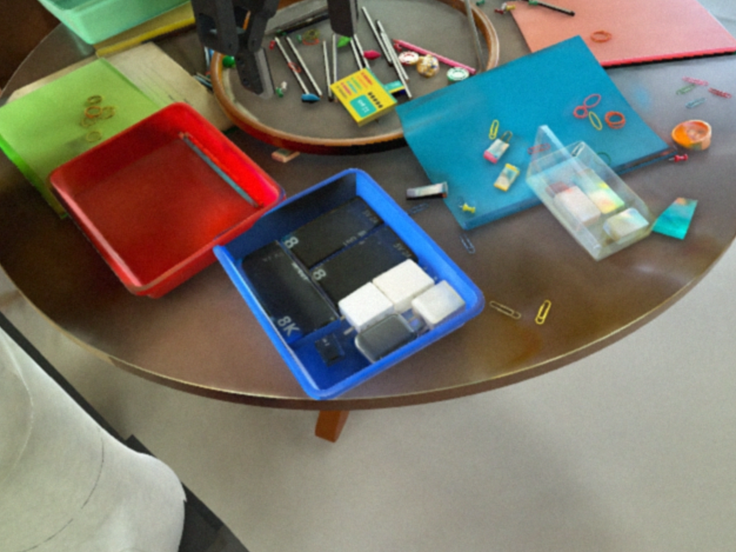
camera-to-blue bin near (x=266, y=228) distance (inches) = 29.1
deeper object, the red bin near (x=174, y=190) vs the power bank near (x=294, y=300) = red bin
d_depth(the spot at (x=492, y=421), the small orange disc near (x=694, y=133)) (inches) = 22.2
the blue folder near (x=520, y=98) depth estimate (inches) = 33.4
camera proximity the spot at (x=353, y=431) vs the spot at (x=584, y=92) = spot at (x=584, y=92)
